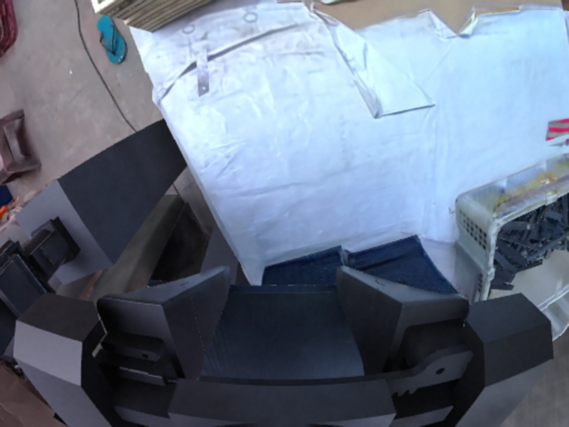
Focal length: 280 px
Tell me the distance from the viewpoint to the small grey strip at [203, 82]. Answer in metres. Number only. 0.395
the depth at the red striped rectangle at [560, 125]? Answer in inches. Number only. 16.8
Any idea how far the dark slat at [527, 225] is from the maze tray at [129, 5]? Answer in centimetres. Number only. 80.5
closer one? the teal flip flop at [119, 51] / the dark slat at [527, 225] dark slat
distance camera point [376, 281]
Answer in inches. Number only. 4.3
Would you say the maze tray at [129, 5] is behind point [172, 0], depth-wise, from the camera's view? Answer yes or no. No
